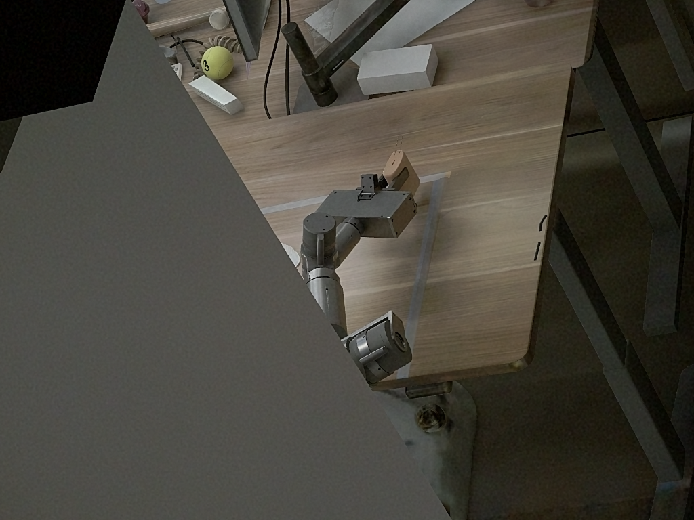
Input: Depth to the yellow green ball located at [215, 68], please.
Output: 16.2 ft
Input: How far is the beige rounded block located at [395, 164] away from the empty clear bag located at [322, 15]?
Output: 2.4 ft
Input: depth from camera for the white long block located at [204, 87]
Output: 16.2 ft
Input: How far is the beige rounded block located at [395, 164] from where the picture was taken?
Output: 14.2 ft
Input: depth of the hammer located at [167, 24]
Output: 16.9 ft
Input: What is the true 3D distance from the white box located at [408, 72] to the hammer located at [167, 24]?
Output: 2.3 ft
